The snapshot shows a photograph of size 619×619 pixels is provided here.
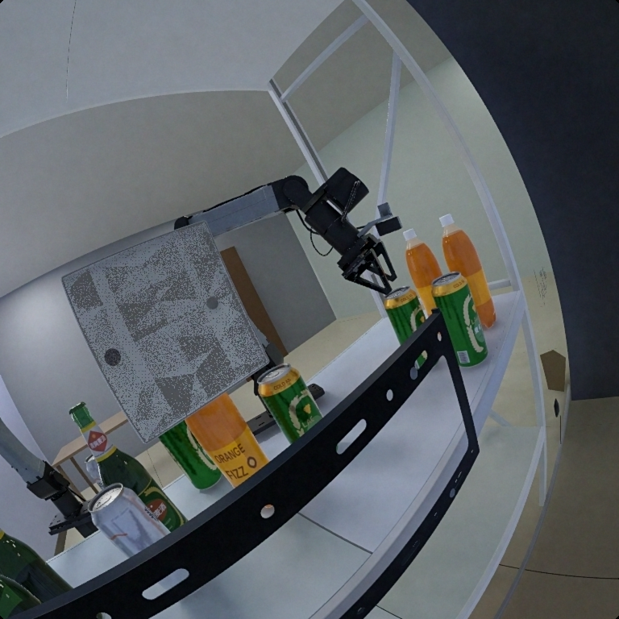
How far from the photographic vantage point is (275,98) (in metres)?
0.900

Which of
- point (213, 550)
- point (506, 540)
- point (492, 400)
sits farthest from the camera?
point (506, 540)

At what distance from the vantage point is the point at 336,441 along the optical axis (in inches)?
7.08

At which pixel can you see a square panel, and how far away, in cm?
(159, 351), 13.4 cm

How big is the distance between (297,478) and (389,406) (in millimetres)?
93

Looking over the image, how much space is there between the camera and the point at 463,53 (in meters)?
0.875

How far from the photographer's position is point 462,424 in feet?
1.176

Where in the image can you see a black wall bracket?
[286,490]

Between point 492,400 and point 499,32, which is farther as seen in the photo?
point 499,32

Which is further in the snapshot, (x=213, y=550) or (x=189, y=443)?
(x=189, y=443)

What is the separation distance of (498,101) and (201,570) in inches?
62.32

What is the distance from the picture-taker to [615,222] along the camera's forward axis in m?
0.753

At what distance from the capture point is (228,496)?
139 millimetres

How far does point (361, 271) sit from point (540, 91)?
1237 mm

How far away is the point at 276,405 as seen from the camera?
1.307ft

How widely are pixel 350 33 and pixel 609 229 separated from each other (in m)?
1.266

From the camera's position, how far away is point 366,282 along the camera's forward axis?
0.501 metres

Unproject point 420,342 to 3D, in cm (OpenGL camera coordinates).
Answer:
(9.8, -3.0, -25.2)

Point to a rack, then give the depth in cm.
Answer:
(485, 396), 39.6 cm

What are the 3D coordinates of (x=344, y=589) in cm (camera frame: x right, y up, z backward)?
(3.4, -27.1, -20.0)
